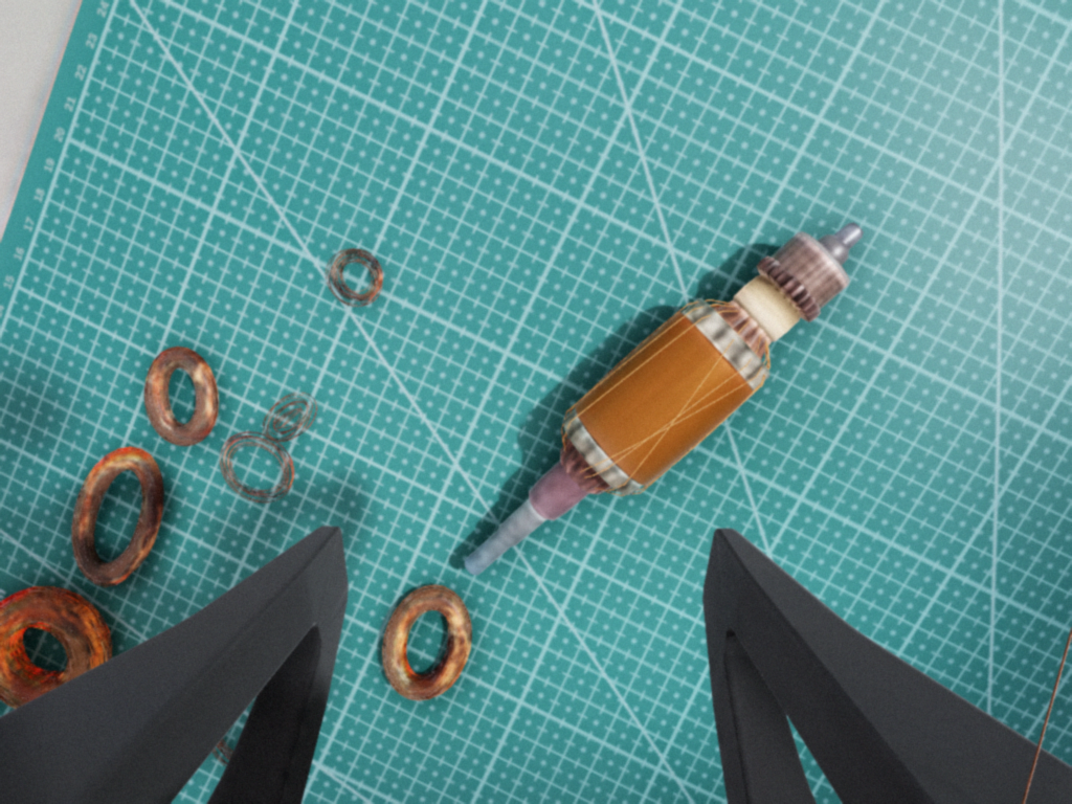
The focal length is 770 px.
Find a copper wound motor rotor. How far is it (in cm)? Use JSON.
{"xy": [687, 400], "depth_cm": 21.2}
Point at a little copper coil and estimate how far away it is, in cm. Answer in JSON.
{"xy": [365, 297], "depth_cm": 24.4}
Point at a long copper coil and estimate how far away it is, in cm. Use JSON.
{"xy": [144, 462], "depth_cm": 25.2}
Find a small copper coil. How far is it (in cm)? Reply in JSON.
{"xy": [168, 358], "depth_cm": 24.6}
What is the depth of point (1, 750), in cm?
6.0
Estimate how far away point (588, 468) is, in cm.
22.4
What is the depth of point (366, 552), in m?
0.254
